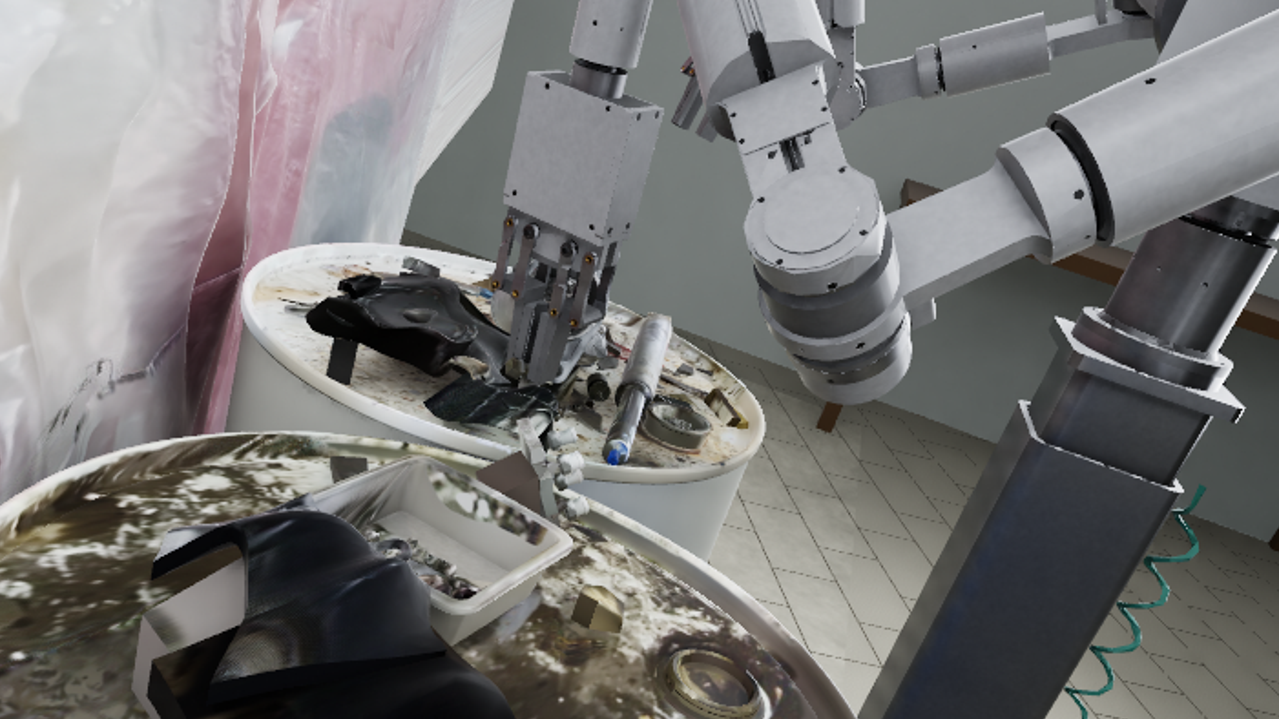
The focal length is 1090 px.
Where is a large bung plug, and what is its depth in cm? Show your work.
Pixel: (739, 694)
Edge pixels: (669, 660), (759, 706)
Apparent size = √((759 − 669)² + (706 − 660)²) = 101 px
Actual size ≈ 6.6 cm
Depth = focal length × actual size ÷ apparent size = 1090 × 6.6 ÷ 101 = 71.2 cm
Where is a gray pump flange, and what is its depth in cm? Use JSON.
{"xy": [506, 475], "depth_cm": 84.1}
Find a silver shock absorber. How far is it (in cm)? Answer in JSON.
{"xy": [641, 364], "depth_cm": 119.4}
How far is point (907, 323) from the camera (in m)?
0.596
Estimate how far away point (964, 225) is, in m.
0.562
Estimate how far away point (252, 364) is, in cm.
109.3
